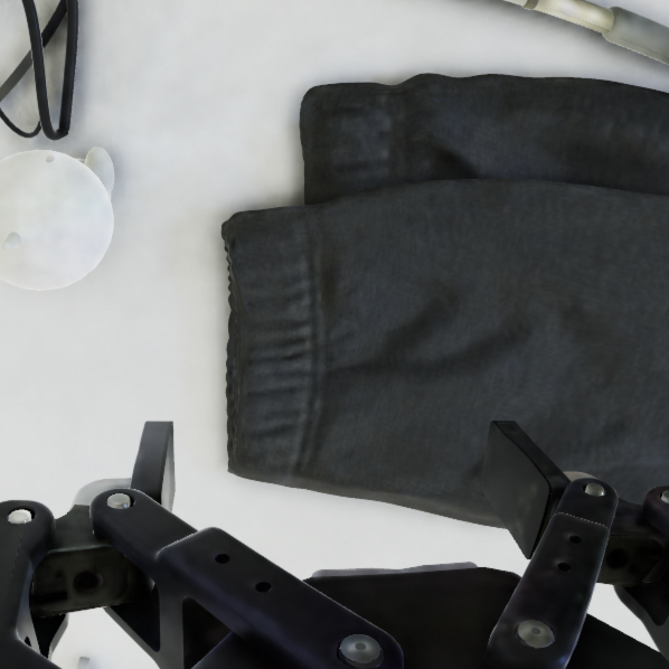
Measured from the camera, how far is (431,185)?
21.7 cm

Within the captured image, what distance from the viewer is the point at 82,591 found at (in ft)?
0.330

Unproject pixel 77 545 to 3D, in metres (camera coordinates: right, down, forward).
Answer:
(-0.047, 0.039, 0.101)

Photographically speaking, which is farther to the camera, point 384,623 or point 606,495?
point 606,495

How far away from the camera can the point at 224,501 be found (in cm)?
28.4

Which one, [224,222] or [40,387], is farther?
[40,387]

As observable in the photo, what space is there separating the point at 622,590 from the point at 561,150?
0.157m

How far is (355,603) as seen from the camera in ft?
0.292

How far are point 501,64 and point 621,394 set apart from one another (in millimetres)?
153

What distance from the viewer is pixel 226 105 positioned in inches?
8.15

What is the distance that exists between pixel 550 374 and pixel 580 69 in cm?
12.6

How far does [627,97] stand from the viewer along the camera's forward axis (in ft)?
0.680

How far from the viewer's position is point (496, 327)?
0.245 m

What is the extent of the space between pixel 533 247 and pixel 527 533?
12.5 cm

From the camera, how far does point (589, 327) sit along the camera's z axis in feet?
0.810

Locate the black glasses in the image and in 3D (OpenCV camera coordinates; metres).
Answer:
(16, 99), at (-0.110, -0.087, 0.186)

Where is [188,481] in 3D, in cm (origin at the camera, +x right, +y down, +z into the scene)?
(-6.8, 7.0, 27.8)

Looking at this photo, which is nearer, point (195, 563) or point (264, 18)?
point (195, 563)
